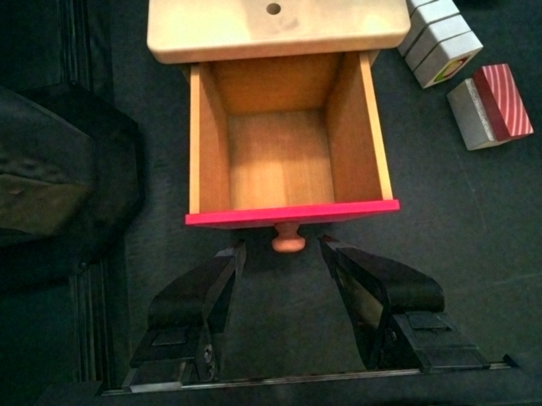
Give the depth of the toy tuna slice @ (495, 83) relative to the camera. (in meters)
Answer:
0.184 m.
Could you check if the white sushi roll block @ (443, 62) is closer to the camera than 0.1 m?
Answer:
Nope.
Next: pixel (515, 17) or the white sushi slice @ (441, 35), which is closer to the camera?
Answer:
The white sushi slice @ (441, 35).
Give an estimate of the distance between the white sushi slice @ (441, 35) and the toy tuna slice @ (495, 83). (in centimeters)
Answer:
7.0 cm.
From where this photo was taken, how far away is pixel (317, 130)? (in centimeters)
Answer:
19.8 cm.
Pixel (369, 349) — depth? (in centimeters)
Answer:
9.3 cm.
